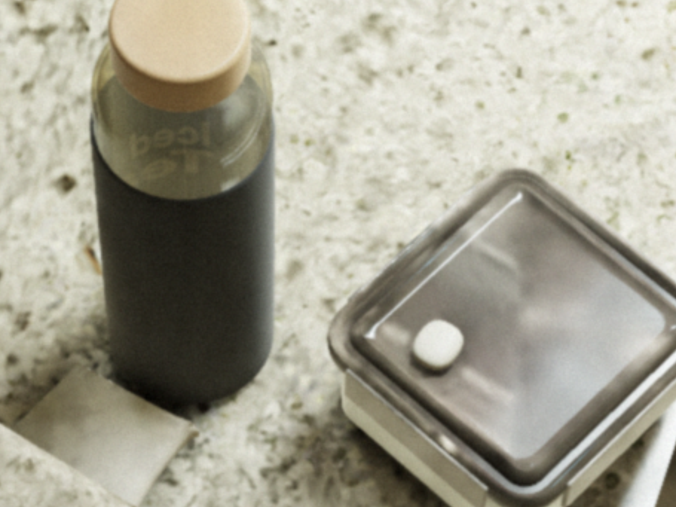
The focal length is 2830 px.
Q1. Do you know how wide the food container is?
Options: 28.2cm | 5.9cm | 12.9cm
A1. 12.9cm

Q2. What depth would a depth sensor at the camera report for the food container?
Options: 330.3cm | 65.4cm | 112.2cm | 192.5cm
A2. 112.2cm

